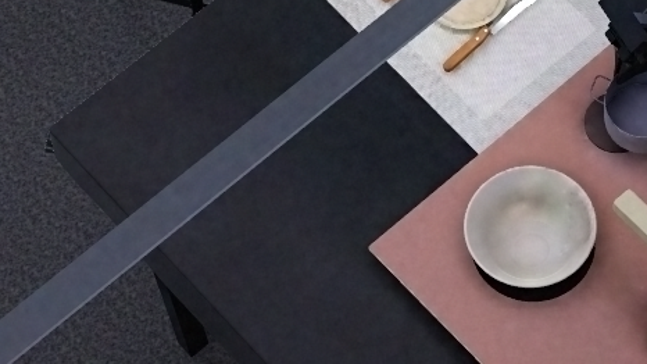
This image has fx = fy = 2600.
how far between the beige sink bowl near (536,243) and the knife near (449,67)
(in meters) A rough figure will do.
0.3

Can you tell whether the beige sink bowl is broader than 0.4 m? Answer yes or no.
no

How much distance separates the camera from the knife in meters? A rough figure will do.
3.9

